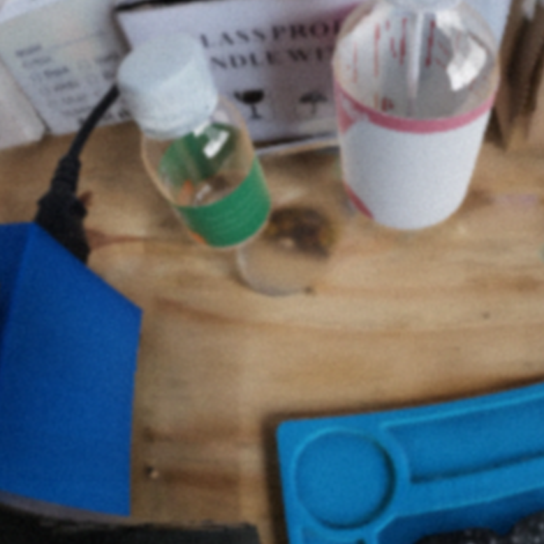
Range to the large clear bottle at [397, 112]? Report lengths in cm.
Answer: 12.5 centimeters, roughly.
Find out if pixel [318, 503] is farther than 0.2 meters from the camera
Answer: no
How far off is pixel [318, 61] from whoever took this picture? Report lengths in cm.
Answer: Approximately 18.0 centimeters.
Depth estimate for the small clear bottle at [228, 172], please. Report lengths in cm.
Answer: About 16.2 centimeters.
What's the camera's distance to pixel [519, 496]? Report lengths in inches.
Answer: 5.5 inches from the camera.
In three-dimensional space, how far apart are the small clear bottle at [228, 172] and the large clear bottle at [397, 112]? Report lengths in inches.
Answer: Approximately 2.7 inches.
